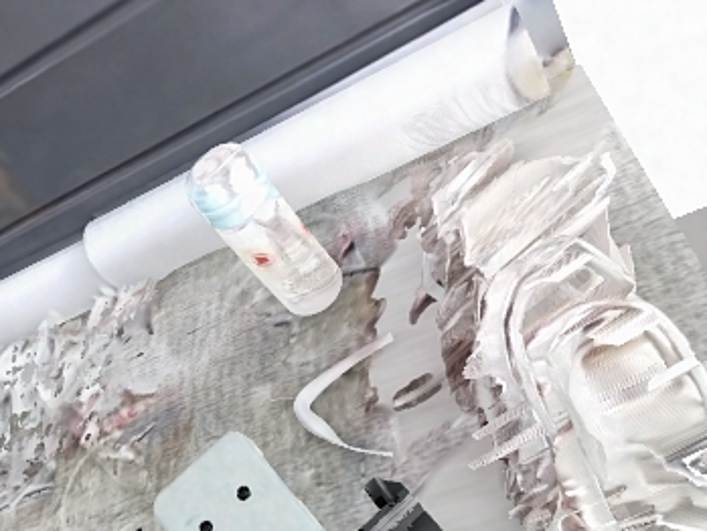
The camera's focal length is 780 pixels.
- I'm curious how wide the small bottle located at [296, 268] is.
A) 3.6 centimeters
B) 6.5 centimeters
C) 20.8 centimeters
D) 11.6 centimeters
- B)
